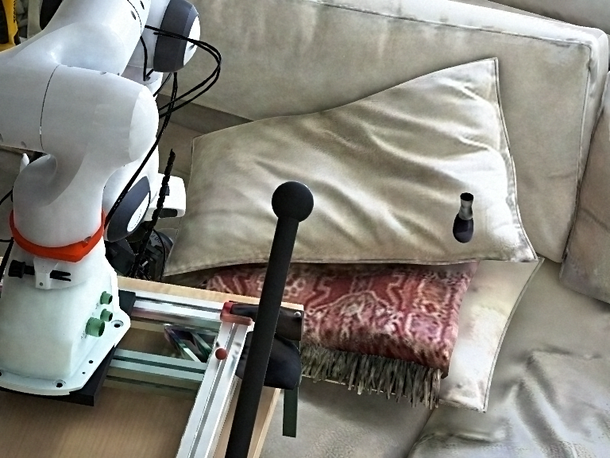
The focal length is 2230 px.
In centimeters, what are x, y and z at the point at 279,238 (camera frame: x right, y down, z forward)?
(-3.1, 1.2, 268.5)

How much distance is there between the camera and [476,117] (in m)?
3.47

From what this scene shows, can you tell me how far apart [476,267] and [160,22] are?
0.77m

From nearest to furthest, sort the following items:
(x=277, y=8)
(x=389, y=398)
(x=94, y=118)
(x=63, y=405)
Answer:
(x=94, y=118)
(x=63, y=405)
(x=389, y=398)
(x=277, y=8)

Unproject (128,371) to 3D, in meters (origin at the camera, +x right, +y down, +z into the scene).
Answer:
(-0.227, 0.183, 2.866)

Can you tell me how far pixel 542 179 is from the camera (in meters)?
3.60

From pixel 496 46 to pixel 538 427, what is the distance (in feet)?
1.98

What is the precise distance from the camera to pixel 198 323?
2954 millimetres

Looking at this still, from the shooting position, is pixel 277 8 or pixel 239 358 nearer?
pixel 239 358

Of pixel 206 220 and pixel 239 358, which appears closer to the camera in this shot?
pixel 239 358

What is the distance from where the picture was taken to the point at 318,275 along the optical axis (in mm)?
3459

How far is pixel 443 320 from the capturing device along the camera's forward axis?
132.09 inches

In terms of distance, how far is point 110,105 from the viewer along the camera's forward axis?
8.718 ft

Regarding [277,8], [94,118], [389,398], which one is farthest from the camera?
[277,8]

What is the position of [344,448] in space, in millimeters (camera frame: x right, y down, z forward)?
(58, 323, 3282)

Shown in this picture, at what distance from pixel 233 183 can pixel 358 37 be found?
0.31 m

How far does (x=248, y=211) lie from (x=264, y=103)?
252 mm

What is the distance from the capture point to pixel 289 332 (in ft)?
9.61

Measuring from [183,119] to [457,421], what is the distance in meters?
0.87

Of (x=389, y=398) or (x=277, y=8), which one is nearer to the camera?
(x=389, y=398)

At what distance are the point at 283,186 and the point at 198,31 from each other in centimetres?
38.6

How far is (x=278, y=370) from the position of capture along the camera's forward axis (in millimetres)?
2881

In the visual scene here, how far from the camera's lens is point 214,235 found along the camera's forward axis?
136.62 inches
